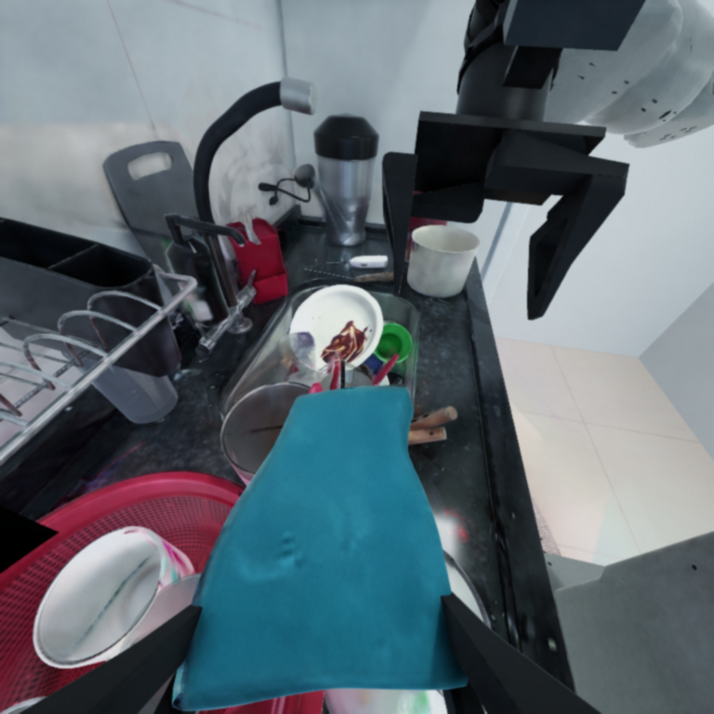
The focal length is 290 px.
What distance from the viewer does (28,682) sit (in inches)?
9.13

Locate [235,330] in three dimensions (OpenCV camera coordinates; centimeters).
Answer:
(-24.5, -5.4, 57.8)

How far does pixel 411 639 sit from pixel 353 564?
0.024 m

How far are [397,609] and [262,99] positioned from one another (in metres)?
0.450

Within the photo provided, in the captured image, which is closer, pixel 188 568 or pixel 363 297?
pixel 188 568

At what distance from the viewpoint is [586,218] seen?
0.528 ft

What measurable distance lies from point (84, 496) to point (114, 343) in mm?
139

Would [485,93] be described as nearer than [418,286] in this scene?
Yes

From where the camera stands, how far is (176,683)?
0.074 m

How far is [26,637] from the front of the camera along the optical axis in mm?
238

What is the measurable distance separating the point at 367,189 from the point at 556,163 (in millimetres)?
741

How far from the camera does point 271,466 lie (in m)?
0.122

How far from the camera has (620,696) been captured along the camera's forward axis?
0.311 meters

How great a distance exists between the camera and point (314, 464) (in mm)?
122

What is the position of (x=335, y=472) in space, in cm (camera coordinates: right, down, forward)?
(-0.9, 4.8, 11.8)

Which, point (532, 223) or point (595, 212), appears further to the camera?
point (532, 223)

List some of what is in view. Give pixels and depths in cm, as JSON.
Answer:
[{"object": "black domed lid", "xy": [340, 138], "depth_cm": 69.2}, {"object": "cream pot", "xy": [450, 262], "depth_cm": 62.8}, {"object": "white plate", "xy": [347, 330], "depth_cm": 69.9}, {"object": "tall grey container", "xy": [351, 180], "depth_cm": 76.2}, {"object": "blue sponge", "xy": [313, 511], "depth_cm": 10.6}]

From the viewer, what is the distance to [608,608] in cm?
34.3
